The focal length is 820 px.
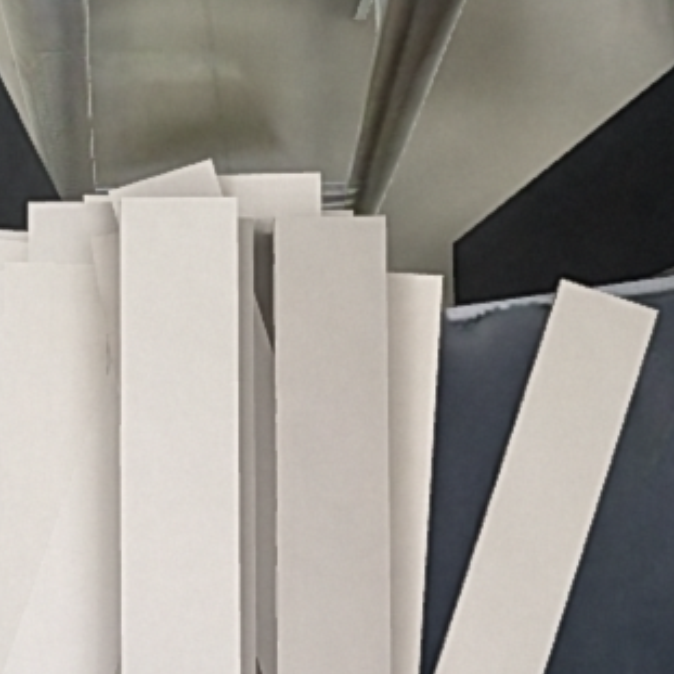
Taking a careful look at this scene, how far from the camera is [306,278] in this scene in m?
0.198

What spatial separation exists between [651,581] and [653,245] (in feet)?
1.581

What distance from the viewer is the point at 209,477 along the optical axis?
179 millimetres

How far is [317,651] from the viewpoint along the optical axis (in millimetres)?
186

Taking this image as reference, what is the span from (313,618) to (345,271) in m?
0.082

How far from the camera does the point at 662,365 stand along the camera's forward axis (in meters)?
0.234

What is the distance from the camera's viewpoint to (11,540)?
0.189 m

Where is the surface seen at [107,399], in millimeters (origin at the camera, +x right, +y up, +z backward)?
(-57, -15, -198)

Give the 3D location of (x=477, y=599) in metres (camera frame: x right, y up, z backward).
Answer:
(0.036, -0.068, -0.213)

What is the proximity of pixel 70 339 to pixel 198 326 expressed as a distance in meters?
0.038

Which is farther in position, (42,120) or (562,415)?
(42,120)

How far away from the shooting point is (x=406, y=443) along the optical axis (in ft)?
0.699

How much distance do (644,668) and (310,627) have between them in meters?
0.094

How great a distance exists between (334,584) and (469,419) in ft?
0.195

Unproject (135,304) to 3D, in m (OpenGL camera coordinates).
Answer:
(-0.046, 0.007, -0.182)

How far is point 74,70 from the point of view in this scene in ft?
2.104

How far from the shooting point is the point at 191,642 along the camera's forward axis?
6.81 inches

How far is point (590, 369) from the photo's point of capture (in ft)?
0.746

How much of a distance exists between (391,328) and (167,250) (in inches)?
2.48
